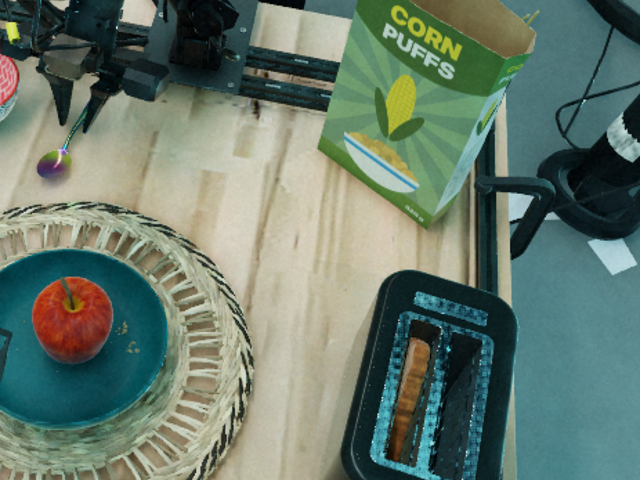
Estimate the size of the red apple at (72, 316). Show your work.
Actual size ≈ 8.2 cm
Edge pixels: (72, 277), (72, 363)
Size in pixels = 363 - 277 = 86 px
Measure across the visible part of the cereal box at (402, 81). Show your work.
Actual size ≈ 17.3 cm
Edge pixels: (344, 51), (490, 127)
Size in pixels = √((490 - 344)² + (127 - 51)²) = 165 px
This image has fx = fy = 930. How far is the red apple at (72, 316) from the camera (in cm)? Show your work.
Depth = focal length × actual size / size in pixels = 930 × 8.2 / 86 = 88.7 cm
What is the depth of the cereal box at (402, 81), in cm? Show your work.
Depth = focal length × actual size / size in pixels = 930 × 17.3 / 165 = 97.5 cm
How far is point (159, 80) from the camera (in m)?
1.02
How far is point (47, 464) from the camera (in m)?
0.85
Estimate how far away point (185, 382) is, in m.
0.91
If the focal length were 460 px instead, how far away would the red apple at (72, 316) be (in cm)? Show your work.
Depth = focal length × actual size / size in pixels = 460 × 8.2 / 86 = 43.9 cm
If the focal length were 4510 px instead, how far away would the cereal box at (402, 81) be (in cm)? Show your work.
Depth = focal length × actual size / size in pixels = 4510 × 17.3 / 165 = 472.9 cm
